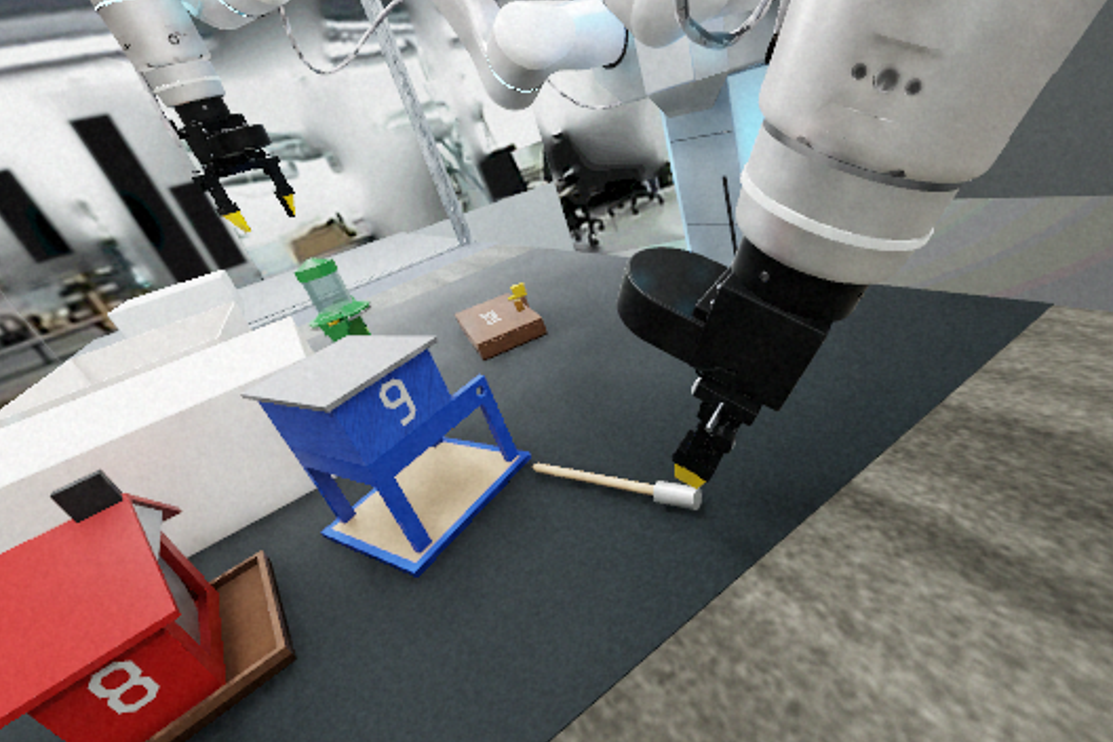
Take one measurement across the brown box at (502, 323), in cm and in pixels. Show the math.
Real span ≈ 11.6 cm
Endpoints: (470, 339), (530, 310)
Span in pixels = sqrt((530 - 470)^2 + (339 - 310)^2) = 67 px
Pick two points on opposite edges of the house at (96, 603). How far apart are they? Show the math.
Real span ≈ 16.5 cm
Endpoints: (44, 532), (193, 734)
Span in pixels = sqrt((193 - 44)^2 + (734 - 532)^2) = 251 px
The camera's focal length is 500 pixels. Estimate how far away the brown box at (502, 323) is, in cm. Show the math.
Distance = focal length * real span / span in pixels = 500 * 11.6 / 67 = 86.6 cm
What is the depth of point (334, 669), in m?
0.35
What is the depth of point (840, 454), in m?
0.41
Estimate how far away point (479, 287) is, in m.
1.22
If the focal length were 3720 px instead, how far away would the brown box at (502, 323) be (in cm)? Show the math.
Distance = focal length * real span / span in pixels = 3720 * 11.6 / 67 = 644.1 cm
